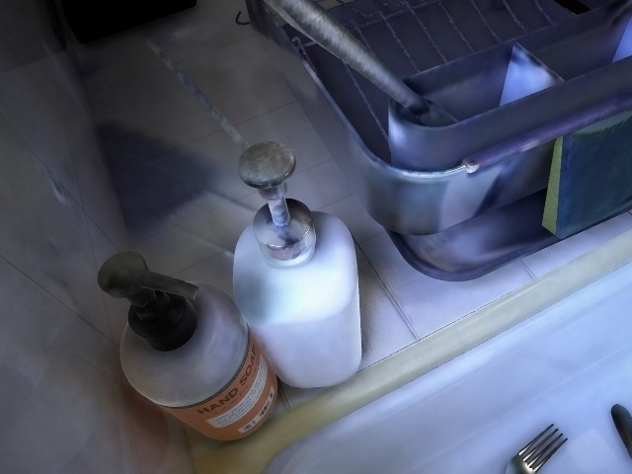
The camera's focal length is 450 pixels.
For the white soap dispenser @ (x=307, y=332) and the utensil @ (x=319, y=16), whose distance to the camera is larger?
the white soap dispenser
How far is the fork @ (x=523, y=467) from where the picture was taken, in centimeters?
43.0 centimetres
For this image, determine the depth of point (x=519, y=320). (in centimeters)
35.9 centimetres
Which of point (x=553, y=29) and point (x=172, y=107) is at the front, depth-wise?
point (x=553, y=29)
For point (x=630, y=395) and point (x=348, y=454), which is farther from the camera?
point (x=630, y=395)
So is point (x=195, y=100) further from the camera than 35 centimetres, would you say? Yes or no?
yes
What is the distance between the utensil @ (x=319, y=16) and point (x=553, y=29), measured point to point, in centimeters?
18.8 centimetres
How far does the camera sit from point (x=524, y=437), in centimeters?
44.3 centimetres
